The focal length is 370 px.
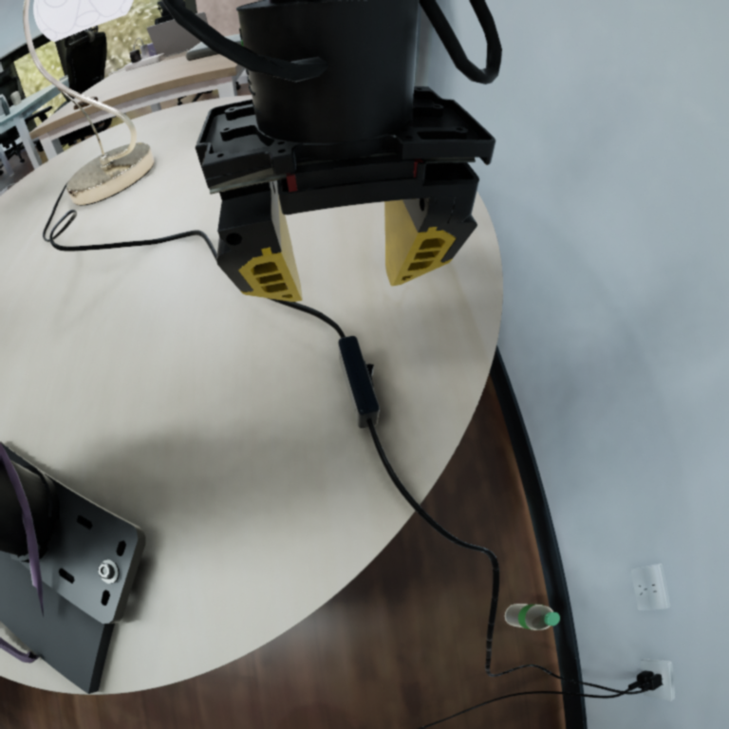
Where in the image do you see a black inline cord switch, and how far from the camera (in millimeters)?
[360,392], 232 millimeters

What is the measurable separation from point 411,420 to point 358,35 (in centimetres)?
22.0

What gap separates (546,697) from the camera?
0.625 meters

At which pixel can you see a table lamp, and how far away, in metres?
(138, 161), 0.424 metres

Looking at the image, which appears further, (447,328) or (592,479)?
(592,479)

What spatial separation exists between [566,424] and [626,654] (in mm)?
542

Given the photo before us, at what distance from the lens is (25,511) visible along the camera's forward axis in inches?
5.79

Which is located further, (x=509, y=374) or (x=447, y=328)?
(x=509, y=374)

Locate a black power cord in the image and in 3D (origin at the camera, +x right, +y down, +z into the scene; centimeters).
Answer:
(491,557), at (9.3, 14.2, 24.0)

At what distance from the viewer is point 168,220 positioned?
1.235 ft

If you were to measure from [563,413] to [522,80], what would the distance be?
819mm

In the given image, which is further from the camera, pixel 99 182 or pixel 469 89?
pixel 469 89

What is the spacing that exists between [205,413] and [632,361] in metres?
0.645

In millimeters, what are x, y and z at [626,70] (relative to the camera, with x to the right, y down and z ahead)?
(434, -485, 373)

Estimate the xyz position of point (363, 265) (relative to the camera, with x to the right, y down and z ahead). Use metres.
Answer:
(-0.001, -0.090, 0.333)

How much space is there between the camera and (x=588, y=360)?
66.7 centimetres

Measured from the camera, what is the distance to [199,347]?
278mm

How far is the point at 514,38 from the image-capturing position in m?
0.642

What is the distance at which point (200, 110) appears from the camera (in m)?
0.611

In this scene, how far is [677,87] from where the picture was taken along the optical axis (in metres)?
0.294
